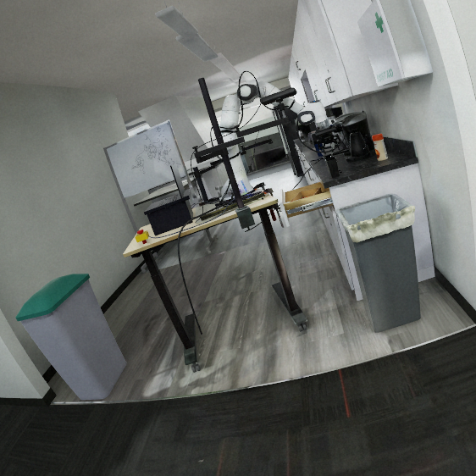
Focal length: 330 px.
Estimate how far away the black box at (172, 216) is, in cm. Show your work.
Physical size ≈ 26.5 cm
Edge pixels: (150, 225), (192, 210)
Apparent size = √((192 - 150)² + (225 - 210)²) = 45 px
Depth = focal length · physical size / apparent size = 330 · 26.5 / 45 = 194.3 cm
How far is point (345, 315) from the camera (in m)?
2.117
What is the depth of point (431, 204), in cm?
189.6
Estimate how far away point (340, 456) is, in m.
1.144
